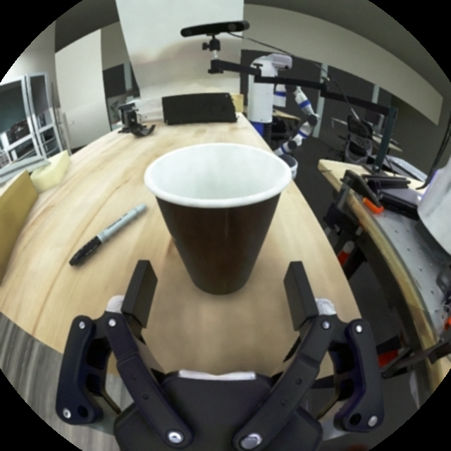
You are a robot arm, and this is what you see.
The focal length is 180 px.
<question>how much left or right till im lined up with the marker pen
(A) 13.1cm left
(B) 13.1cm right</question>
<answer>A</answer>
<question>How much more must the gripper move forward for its fingers to be level with the marker pen?
(A) 5.3cm
(B) 9.5cm</question>
<answer>B</answer>
<question>How far should the hand move laterally to line up with point (x=177, y=285)?
(A) 4.1cm left
(B) 4.1cm right</question>
<answer>A</answer>
